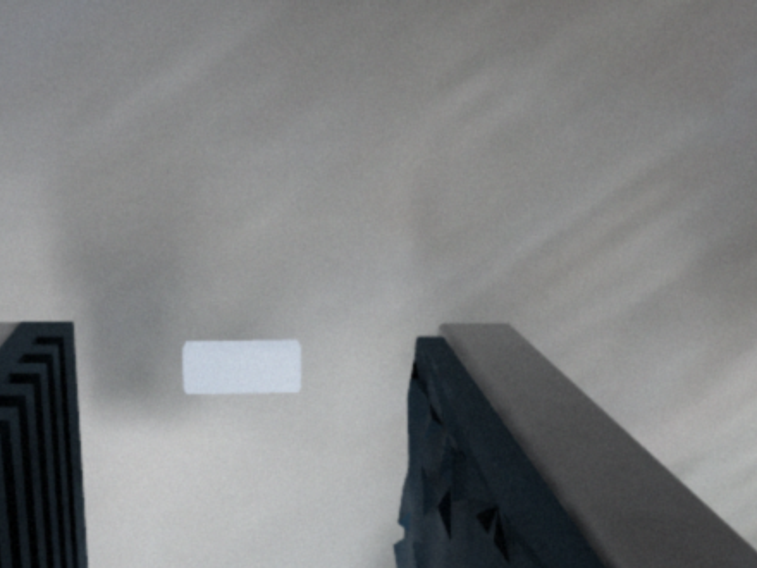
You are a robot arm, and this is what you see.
To aim at the small white connector housing at (210,360), where should the TCP go, across and up or down, in mm? left 3, up 3
To aim at point (240,346), where should the TCP go, across and up or down, in mm? right 0, up 4
To aim at point (196,370), where should the TCP go, across and up or down, in mm? left 4, up 1
So how far away from us is the small white connector housing at (210,360) in this picture, in mm? 91
